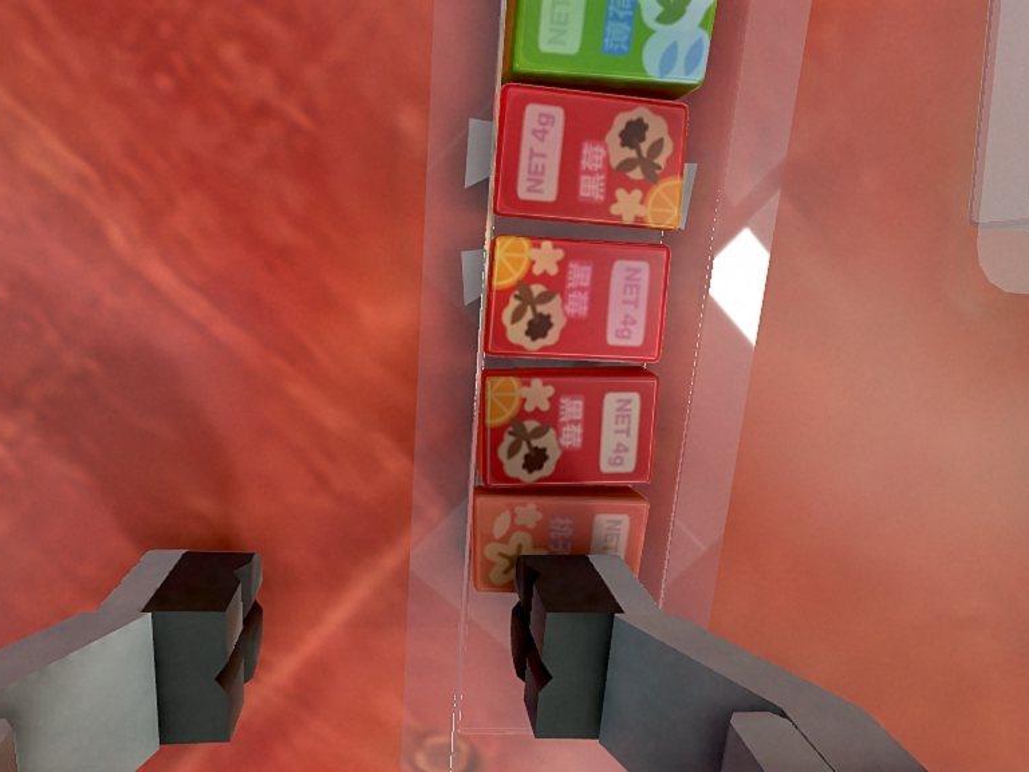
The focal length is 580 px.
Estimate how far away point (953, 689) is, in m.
0.106
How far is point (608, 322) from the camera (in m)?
0.079
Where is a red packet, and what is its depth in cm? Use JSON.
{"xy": [540, 319], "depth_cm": 7.8}
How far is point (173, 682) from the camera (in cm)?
6.7
